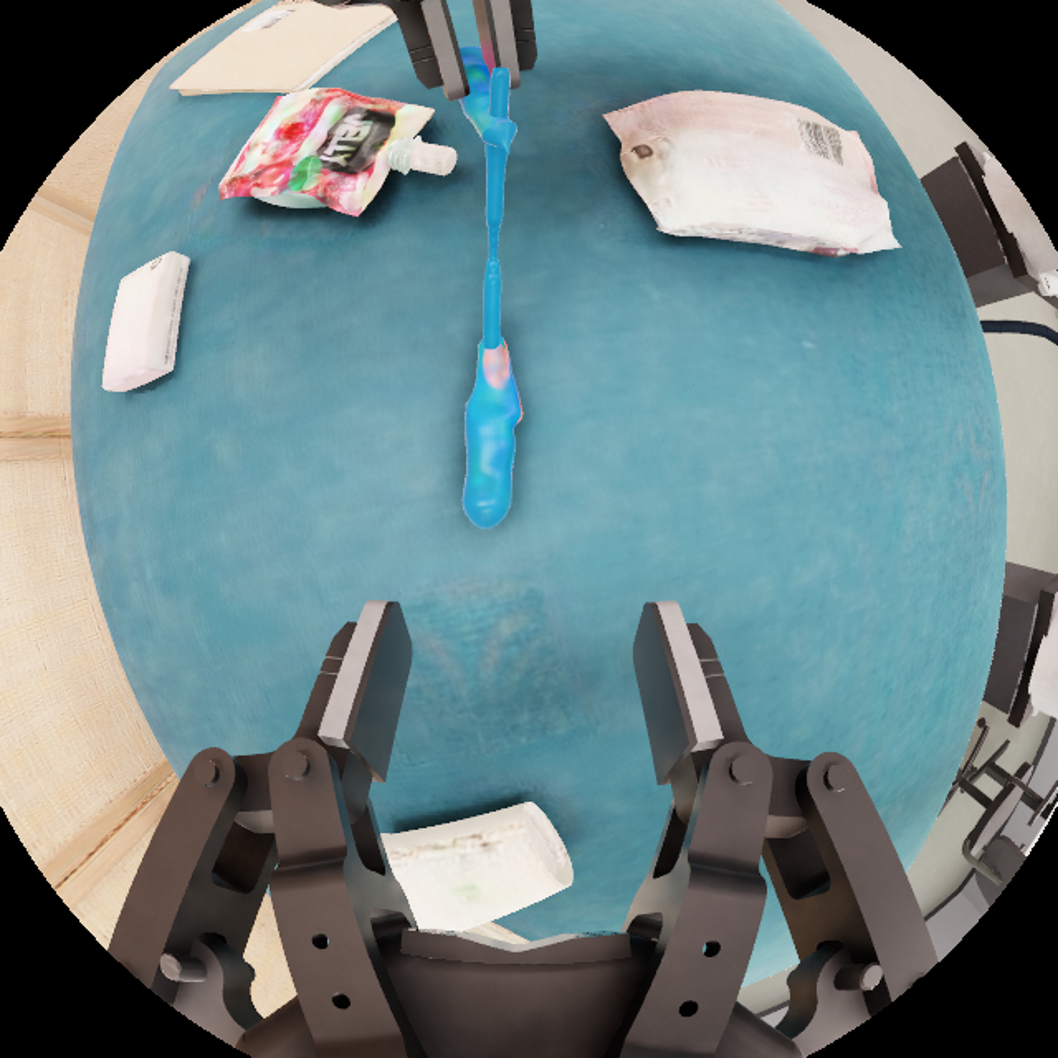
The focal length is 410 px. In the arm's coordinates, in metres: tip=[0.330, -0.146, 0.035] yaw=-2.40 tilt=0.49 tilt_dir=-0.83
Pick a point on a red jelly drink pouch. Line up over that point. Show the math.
Red jelly drink pouch: at (285, 169)
Spot straight below the gripper: (524, 564)
Gap right in the picture ≈ -0.118 m
Gap up in the picture ≈ 0.197 m
Picture right, in the arm's axes = (cos(yaw), sin(yaw)) = (cos(-2.40), sin(-2.40)) = (-0.737, -0.675)
Picture up, in the arm's axes = (-sin(yaw), cos(yaw)) = (0.675, -0.737)
Move = gap right · picture right + gap up · picture up = -0.118 · (-0.737, -0.675) + 0.197 · (0.675, -0.737) = (0.220, -0.066) m
Goal = tip + move = (0.330, -0.146) + (0.220, -0.066) = (0.550, -0.212) m
Length of the move = √(0.220² + (-0.066)²) = 0.230 m
Lined up already (within 0.02 m)? 0.230 ≥ 0.02, so no
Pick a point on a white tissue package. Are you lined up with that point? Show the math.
White tissue package: at (690, 189)
Spot straight below the gripper: (524, 564)
Gap right in the picture ≈ 0.075 m
Gap up in the picture ≈ 0.173 m
Picture right, in the arm's axes = (cos(yaw), sin(yaw)) = (cos(-2.40), sin(-2.40)) = (-0.737, -0.675)
Picture up, in the arm's axes = (-sin(yaw), cos(yaw)) = (0.675, -0.737)
Move = gap right · picture right + gap up · picture up = 0.075 · (-0.737, -0.675) + 0.173 · (0.675, -0.737) = (0.062, -0.178) m
Goal = tip + move = (0.330, -0.146) + (0.062, -0.178) = (0.392, -0.324) m
Length of the move = √(0.062² + (-0.178)²) = 0.188 m
Lined up (within 0.02 m)? 0.188 ≥ 0.02, so no
